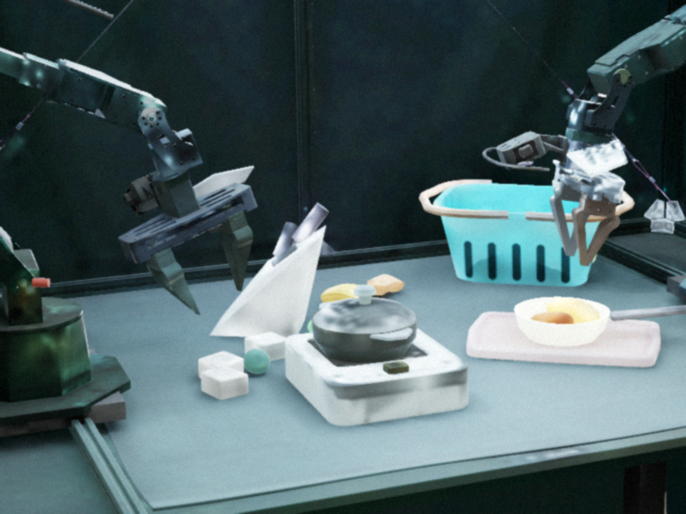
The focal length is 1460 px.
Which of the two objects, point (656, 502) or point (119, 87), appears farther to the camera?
point (656, 502)

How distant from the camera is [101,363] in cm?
160.0

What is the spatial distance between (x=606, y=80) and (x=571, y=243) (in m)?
0.209

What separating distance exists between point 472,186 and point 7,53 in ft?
2.885

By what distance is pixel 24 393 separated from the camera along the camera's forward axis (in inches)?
58.60

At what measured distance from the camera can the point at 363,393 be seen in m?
1.499

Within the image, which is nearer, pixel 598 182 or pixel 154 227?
pixel 154 227

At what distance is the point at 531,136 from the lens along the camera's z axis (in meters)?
1.702

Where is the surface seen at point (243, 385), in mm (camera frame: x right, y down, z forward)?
(-109, 140, 1597)

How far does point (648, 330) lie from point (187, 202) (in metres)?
0.596

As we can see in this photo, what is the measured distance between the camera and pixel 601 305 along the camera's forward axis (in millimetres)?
1765

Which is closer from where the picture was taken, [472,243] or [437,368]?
[437,368]

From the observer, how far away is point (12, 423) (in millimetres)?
1451

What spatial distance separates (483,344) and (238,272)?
1.060ft

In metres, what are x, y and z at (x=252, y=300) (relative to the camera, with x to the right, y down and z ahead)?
(-0.111, 0.053, 1.786)

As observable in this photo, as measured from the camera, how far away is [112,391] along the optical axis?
151.6 centimetres

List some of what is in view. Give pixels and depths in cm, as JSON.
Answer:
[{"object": "pink tray", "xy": [643, 337], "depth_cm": 174.0}, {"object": "white holder", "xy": [279, 298], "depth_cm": 177.9}, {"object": "dark cookware", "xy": [337, 315], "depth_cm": 157.1}, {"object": "white toy stove", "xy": [440, 369], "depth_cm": 153.3}, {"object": "white pan", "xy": [585, 329], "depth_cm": 170.0}]

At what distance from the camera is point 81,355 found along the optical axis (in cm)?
152.8
